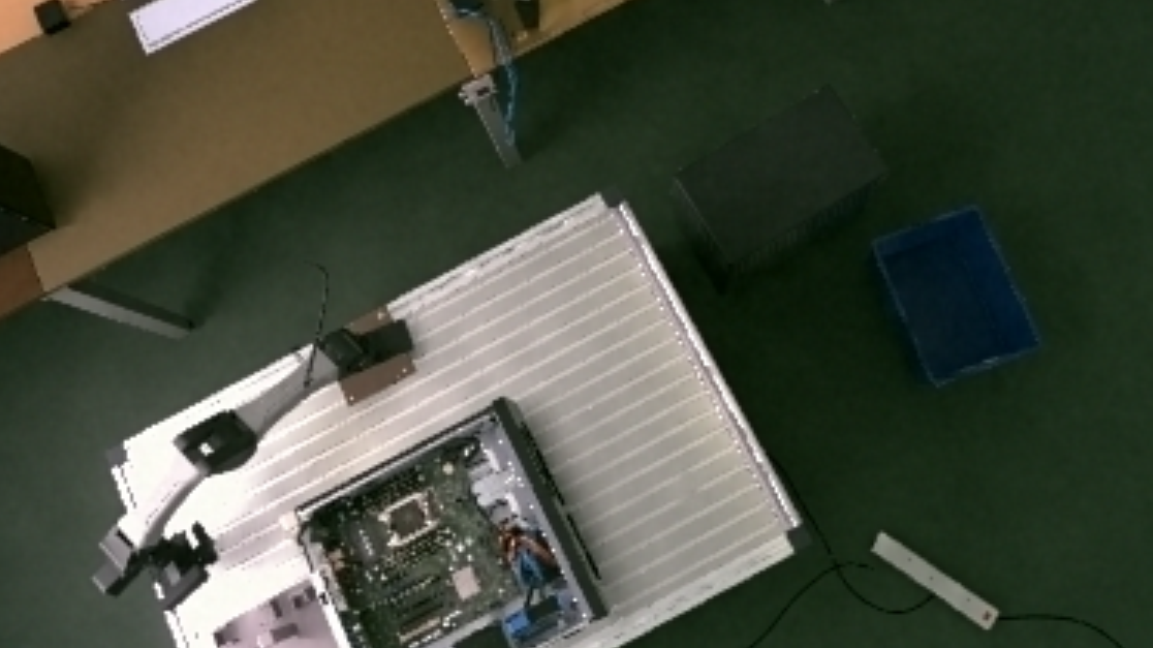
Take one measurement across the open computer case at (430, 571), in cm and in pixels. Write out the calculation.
Real span ≈ 47.1 cm
Edges: (329, 626), (563, 502)
Span in pixels = √((563 − 329)² + (626 − 502)²) = 265 px
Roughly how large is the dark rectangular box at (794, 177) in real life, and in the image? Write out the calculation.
Real span ≈ 53.5 cm
Edges: (687, 241), (864, 136)
Span in pixels = √((864 − 687)² + (241 − 136)²) = 206 px
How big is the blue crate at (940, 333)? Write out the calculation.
Real span ≈ 40.4 cm
Edges: (919, 223), (982, 369)
Span in pixels = √((982 − 919)² + (369 − 223)²) = 159 px
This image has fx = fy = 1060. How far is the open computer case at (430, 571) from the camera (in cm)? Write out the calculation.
Depth = focal length × real span / span in pixels = 1060 × 47.1 / 265 = 188.4 cm
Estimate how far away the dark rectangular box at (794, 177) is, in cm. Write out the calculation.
Depth = focal length × real span / span in pixels = 1060 × 53.5 / 206 = 275.3 cm
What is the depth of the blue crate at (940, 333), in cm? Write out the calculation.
Depth = focal length × real span / span in pixels = 1060 × 40.4 / 159 = 269.3 cm
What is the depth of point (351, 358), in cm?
200.7
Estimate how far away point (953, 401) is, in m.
2.835
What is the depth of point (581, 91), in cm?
314.6
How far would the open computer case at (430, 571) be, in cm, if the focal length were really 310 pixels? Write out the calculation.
Depth = focal length × real span / span in pixels = 310 × 47.1 / 265 = 55.1 cm
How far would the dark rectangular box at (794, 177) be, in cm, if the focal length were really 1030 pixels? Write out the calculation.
Depth = focal length × real span / span in pixels = 1030 × 53.5 / 206 = 267.5 cm
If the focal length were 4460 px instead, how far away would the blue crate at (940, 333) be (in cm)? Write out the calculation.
Depth = focal length × real span / span in pixels = 4460 × 40.4 / 159 = 1133.2 cm
